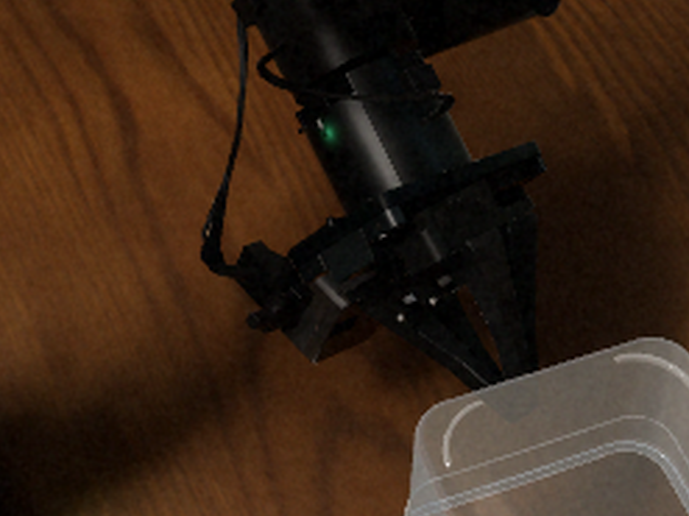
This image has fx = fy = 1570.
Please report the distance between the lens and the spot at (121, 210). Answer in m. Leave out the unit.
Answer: 0.844
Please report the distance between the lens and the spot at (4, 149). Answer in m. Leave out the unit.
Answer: 0.874
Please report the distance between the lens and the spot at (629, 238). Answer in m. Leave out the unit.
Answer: 0.826
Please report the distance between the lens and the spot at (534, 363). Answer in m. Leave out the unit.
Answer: 0.633
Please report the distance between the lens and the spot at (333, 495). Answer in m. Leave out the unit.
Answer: 0.735
